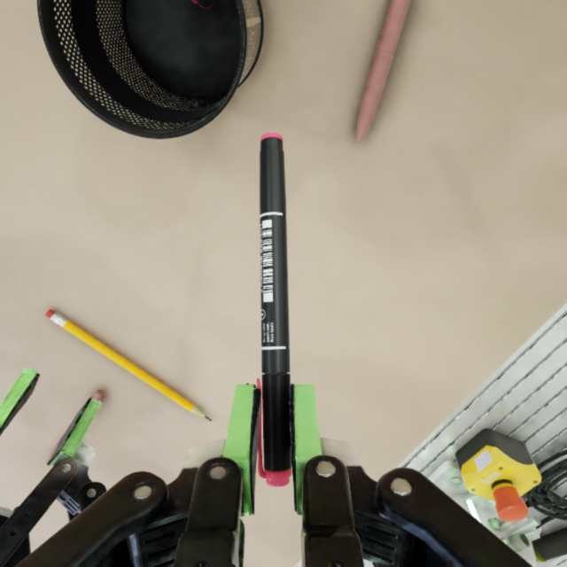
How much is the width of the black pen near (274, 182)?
0.4 inches
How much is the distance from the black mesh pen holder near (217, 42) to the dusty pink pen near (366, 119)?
4.0 inches
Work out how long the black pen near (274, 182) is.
3.7 inches
